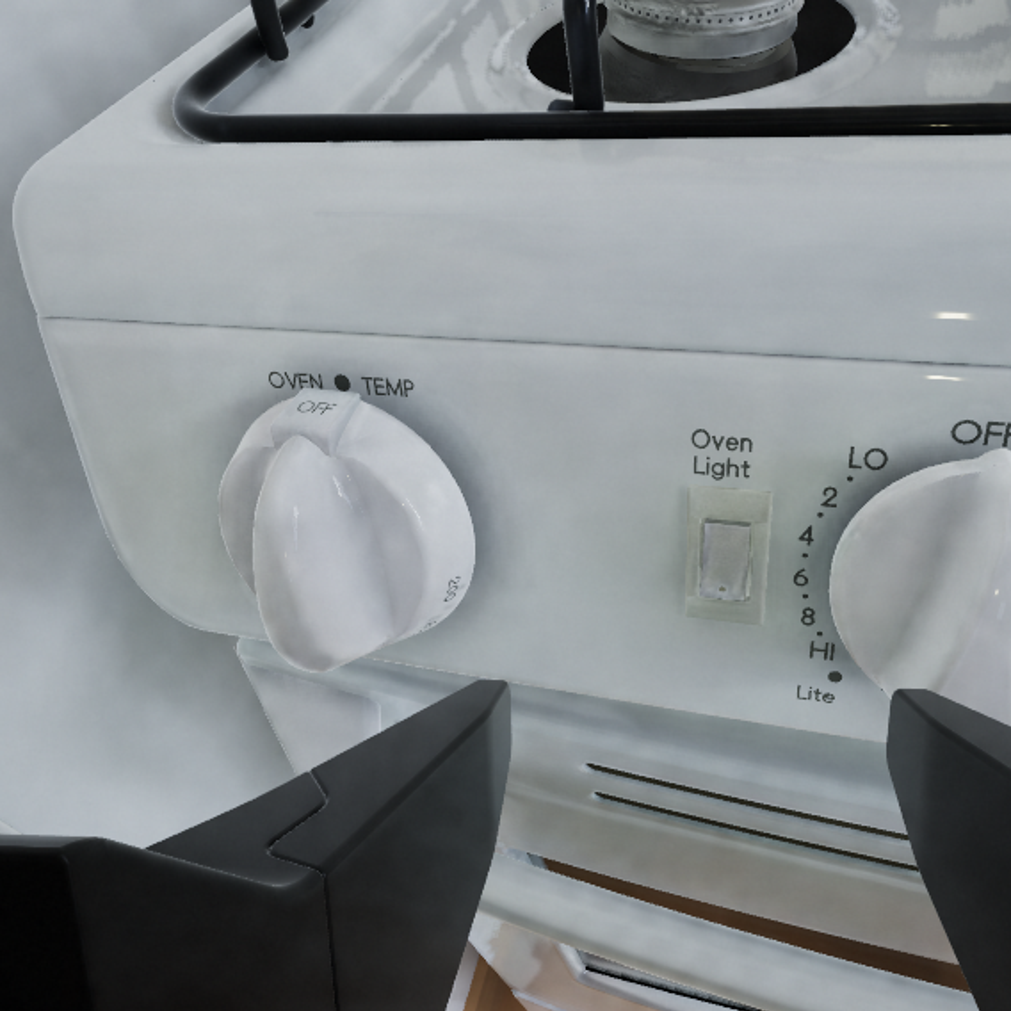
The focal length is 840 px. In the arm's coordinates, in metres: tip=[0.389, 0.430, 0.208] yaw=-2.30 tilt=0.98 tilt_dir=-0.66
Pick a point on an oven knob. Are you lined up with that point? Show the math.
Oven knob: pixel (380, 556)
Where the gripper would land if it went straight down: (718, 987)
Gap right in the image ≈ -0.066 m
Gap up in the image ≈ 0.057 m
Image right, in the arm's axes = (cos(yaw), sin(yaw)) = (cos(-2.30), sin(-2.30)) = (-0.666, -0.746)
Image up, in the arm's axes = (-sin(yaw), cos(yaw)) = (0.746, -0.666)
Move = gap right × image right + gap up × image up = -0.066 × (-0.666, -0.746) + 0.057 × (0.746, -0.666) = (0.086, 0.011) m
Target = tip + move = (0.389, 0.430) + (0.086, 0.011) = (0.475, 0.441) m
Distance to move = √(0.086² + 0.011²) = 0.087 m
Lined up (within 0.02 m)? 0.087 ≥ 0.02, so no
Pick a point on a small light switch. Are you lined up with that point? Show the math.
Small light switch: pixel (721, 540)
Where the gripper would land if it went straight down: (718, 987)
Gap right in the image ≈ 0.006 m
Gap up in the image ≈ 0.061 m
Image right, in the arm's axes = (cos(yaw), sin(yaw)) = (cos(-2.30), sin(-2.30)) = (-0.666, -0.746)
Image up, in the arm's axes = (-sin(yaw), cos(yaw)) = (0.746, -0.666)
Move = gap right × image right + gap up × image up = 0.006 × (-0.666, -0.746) + 0.061 × (0.746, -0.666) = (0.042, -0.045) m
Target = tip + move = (0.389, 0.430) + (0.042, -0.045) = (0.431, 0.385) m
Distance to move = √(0.042² + (-0.045)²) = 0.062 m
Lined up (within 0.02 m)? 0.062 ≥ 0.02, so no
